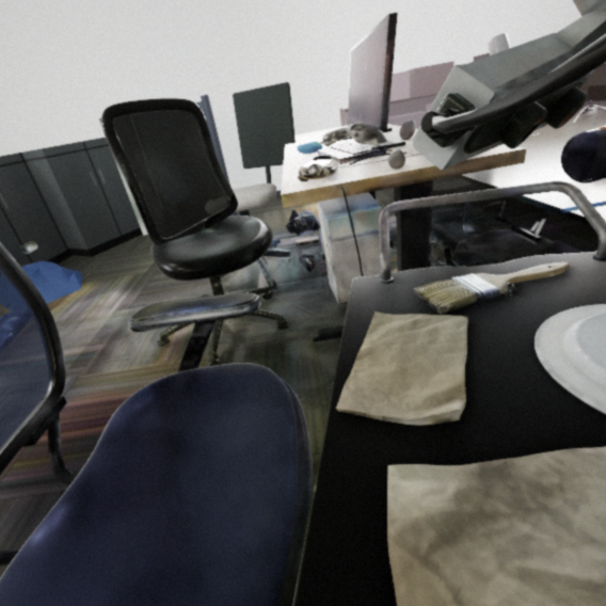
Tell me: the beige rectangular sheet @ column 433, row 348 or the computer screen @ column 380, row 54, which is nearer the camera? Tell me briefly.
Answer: The beige rectangular sheet, I think.
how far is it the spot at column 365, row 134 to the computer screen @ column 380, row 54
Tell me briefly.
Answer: Around 33.5 cm, point to point.
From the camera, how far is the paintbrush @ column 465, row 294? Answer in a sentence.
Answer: It's 43.6 cm away.
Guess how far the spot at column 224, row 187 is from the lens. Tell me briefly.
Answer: 165.6 cm from the camera.
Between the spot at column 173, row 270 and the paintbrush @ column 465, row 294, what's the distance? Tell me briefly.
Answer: ~116.0 cm
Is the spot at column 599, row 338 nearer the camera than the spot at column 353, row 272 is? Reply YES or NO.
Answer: YES
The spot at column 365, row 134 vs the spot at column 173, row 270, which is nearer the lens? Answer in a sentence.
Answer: The spot at column 173, row 270 sits closer.
